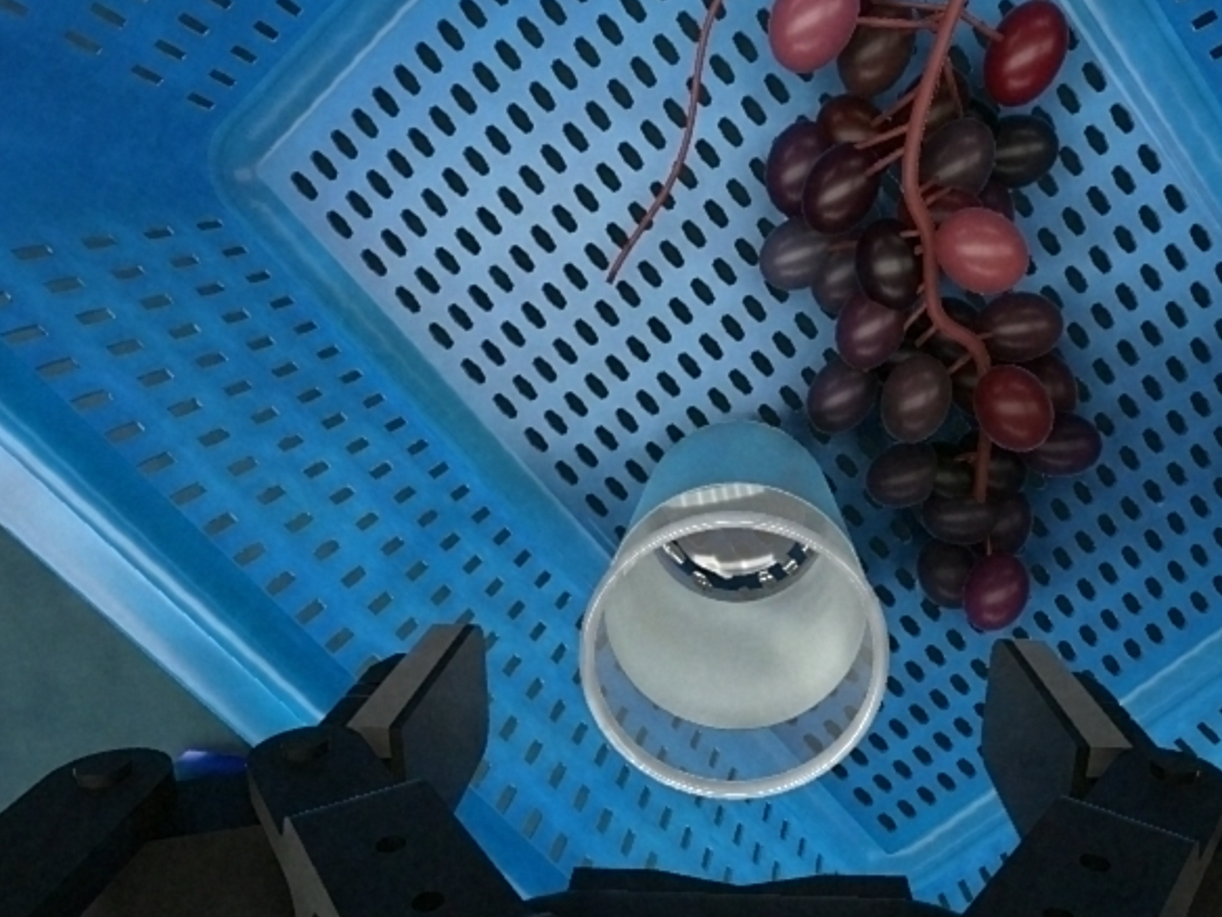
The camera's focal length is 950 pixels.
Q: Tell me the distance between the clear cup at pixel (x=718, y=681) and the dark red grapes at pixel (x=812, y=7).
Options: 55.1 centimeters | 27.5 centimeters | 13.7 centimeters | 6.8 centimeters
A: 13.7 centimeters
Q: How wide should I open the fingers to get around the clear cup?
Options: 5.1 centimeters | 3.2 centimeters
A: 5.1 centimeters
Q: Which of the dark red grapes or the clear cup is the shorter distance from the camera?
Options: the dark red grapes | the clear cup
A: the dark red grapes
